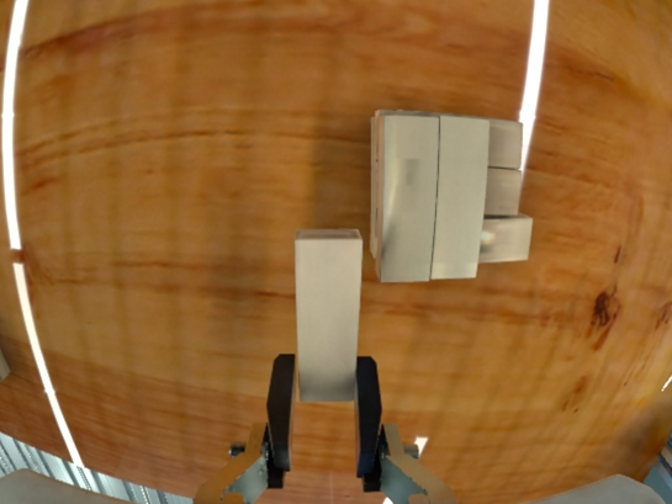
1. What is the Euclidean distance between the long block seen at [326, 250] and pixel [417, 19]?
14.0cm
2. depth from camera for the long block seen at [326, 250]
12.8cm
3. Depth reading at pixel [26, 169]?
17.6cm
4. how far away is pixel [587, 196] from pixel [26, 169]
37.8cm
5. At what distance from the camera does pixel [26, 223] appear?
18.7cm
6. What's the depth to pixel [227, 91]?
17.4cm
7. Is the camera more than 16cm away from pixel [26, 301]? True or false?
true
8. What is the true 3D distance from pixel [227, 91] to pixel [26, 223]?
17.1cm
